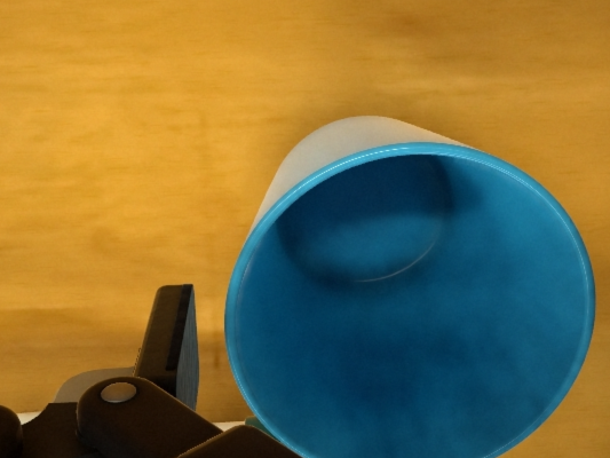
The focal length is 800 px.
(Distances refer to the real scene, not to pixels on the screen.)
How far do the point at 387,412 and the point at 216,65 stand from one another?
0.107 metres

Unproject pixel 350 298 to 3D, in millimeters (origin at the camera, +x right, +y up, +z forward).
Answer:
(14, -21, 243)

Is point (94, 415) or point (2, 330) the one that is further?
point (2, 330)

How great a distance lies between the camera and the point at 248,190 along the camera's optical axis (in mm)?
240

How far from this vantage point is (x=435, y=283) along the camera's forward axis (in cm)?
23.5

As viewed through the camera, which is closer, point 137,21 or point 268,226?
point 268,226

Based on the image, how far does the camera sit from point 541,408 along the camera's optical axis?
0.569 ft

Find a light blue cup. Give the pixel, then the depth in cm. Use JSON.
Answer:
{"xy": [357, 243], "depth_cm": 24.4}

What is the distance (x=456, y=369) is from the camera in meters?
0.202

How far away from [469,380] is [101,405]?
0.369ft

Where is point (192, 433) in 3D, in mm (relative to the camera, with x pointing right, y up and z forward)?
(-14, -26, 102)

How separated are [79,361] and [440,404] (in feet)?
0.400

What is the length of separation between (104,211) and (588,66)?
0.149m

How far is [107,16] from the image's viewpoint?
0.726 ft

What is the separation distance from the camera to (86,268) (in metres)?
0.245

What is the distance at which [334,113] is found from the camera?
0.234m

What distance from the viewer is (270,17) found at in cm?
22.4

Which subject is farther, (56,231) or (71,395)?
(56,231)
